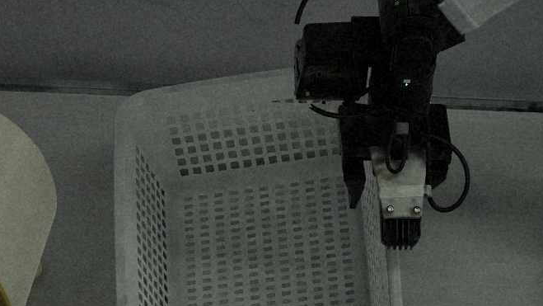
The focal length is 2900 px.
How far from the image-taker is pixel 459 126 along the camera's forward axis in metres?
2.92

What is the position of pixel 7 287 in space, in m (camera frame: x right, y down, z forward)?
(-0.243, 0.124, 2.669)

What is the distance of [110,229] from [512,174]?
40.6cm

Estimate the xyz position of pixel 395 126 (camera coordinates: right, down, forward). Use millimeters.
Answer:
(112, -24, 2623)

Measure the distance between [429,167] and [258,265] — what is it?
0.895ft

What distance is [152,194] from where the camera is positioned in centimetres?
286.9

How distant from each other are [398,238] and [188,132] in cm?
33.5

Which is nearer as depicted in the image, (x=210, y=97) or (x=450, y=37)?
(x=450, y=37)

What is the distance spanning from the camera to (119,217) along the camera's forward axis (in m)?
2.77

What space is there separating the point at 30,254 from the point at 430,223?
40.1cm

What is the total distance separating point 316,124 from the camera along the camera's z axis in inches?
116.33

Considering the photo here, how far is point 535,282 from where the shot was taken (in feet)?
9.11

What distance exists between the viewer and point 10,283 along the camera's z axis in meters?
2.68

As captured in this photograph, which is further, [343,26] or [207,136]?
[207,136]

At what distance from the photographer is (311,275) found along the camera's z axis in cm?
282.4

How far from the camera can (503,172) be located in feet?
9.43

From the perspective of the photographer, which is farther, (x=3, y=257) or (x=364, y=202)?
(x=364, y=202)

